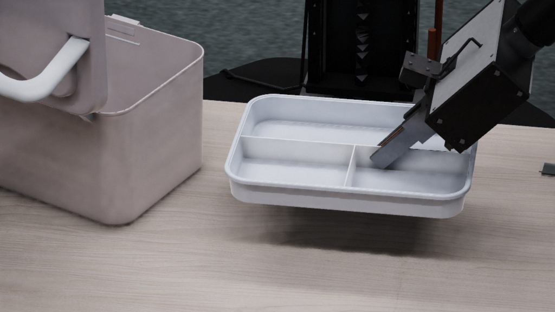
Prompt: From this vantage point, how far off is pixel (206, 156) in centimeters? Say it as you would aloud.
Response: one hundred ninety-five centimetres

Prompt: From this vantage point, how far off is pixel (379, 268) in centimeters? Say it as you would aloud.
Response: one hundred seventy-nine centimetres

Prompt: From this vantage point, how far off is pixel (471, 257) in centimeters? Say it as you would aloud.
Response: one hundred eighty centimetres

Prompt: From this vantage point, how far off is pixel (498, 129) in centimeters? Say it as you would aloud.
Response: one hundred ninety-nine centimetres

